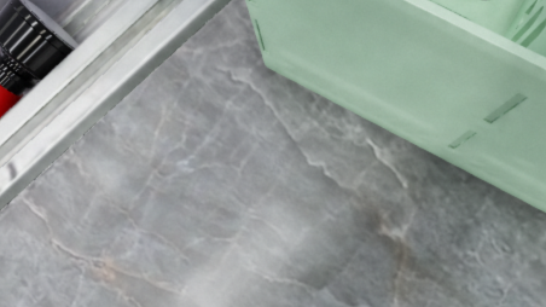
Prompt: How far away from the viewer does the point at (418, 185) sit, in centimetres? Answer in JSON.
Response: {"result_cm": 18.0}

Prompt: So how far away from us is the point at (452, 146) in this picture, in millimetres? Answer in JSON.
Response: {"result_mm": 165}

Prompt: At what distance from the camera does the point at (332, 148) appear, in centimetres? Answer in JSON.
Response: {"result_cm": 18.7}

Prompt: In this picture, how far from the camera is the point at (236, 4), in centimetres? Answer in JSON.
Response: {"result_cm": 20.4}

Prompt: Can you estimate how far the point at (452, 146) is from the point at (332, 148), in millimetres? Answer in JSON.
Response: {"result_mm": 47}

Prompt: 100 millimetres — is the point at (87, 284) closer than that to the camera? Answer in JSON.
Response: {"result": false}

